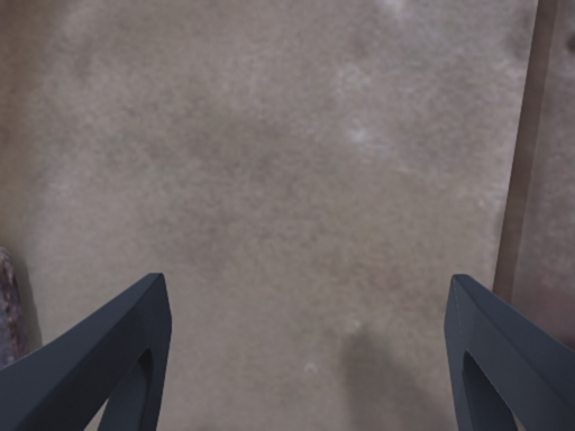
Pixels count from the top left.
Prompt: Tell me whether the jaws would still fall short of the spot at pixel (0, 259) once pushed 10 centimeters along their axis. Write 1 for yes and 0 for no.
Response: 0

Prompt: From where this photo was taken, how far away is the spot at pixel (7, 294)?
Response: 19.0 centimeters

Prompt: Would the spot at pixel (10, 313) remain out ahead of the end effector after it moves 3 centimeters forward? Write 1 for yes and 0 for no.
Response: 1

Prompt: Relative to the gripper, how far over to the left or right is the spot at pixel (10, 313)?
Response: left by 9.4 centimeters

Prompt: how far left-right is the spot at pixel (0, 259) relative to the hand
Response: left by 9.8 centimeters

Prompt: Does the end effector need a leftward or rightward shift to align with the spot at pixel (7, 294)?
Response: left

